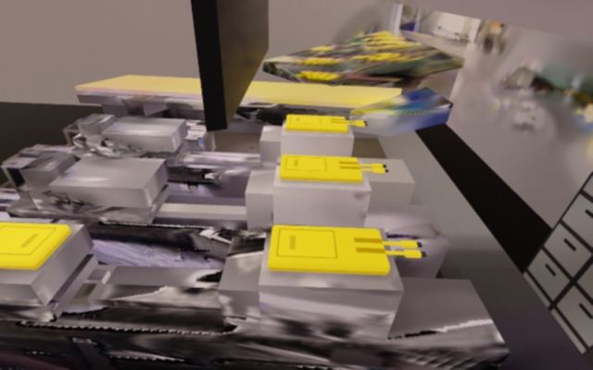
Of the monitor @ (223, 66) and the spot at (256, 46), the camera is closer to the monitor @ (223, 66).
The distance from the camera to the spot at (22, 284) is 0.346 m.
In the comparison between the spot at (210, 84) and the spot at (119, 152), the closer to the camera is the spot at (210, 84).
The distance from the camera to the spot at (377, 236) is 0.386 m.
